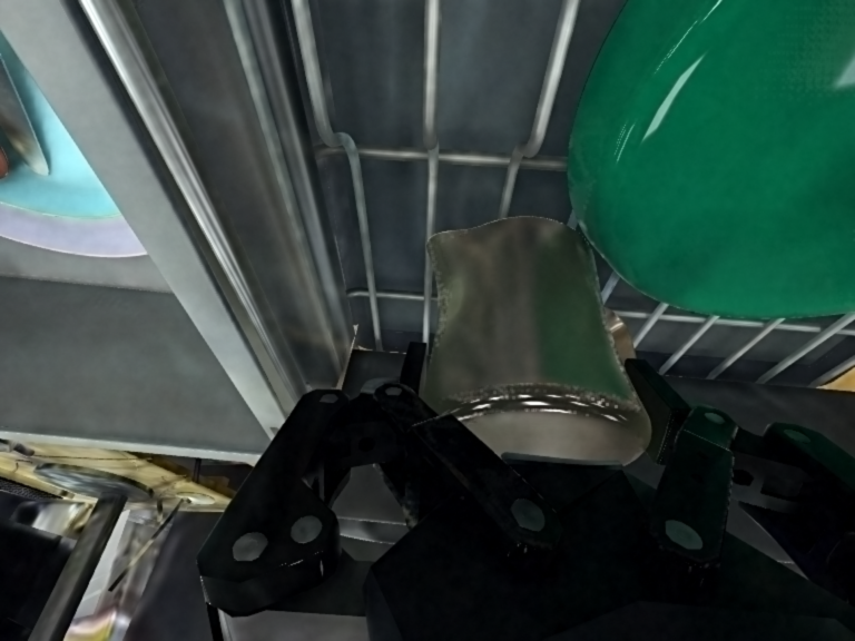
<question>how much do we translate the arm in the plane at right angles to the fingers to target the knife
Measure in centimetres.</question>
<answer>left 24.2; up 9.4</answer>
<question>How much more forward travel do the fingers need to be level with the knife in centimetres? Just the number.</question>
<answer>4.7</answer>
